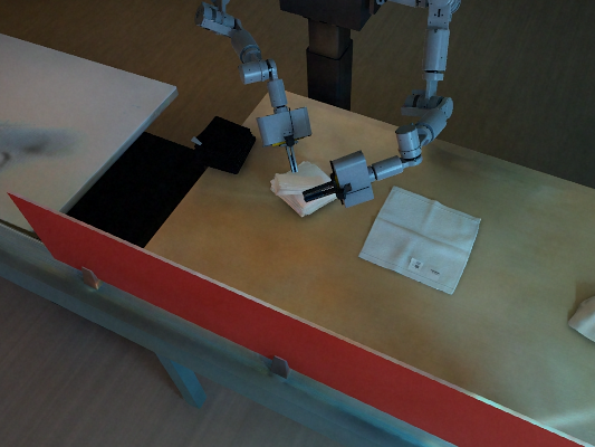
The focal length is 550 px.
(1) What is the depth value of the folded black towel seen at column 221, row 135 (feet)? Round it.
Solution: 6 ft.
(2) What is the depth value of the point at column 445, row 217 (feet)? Round it.
Solution: 6 ft.
(3) What is the depth value of the point at column 86, row 235 (feet)? Round it.
Solution: 4 ft.
(4) What is the depth value of the white towel seen at column 445, row 237 (feet)? Round it.
Solution: 6 ft.
(5) What is the depth value of the point at column 168, row 220 (feet)? Round it.
Solution: 6 ft.
(6) What is the depth value of the point at column 545, row 227 (feet)? Round it.
Solution: 6 ft.
(7) How far away from the viewer does the point at column 487, row 390 sit (feet)? Round it.
Solution: 5 ft.
(8) Judge whether the point at column 102, row 439 lies more than 9 ft away from the camera. Reply YES or NO.
Solution: NO.
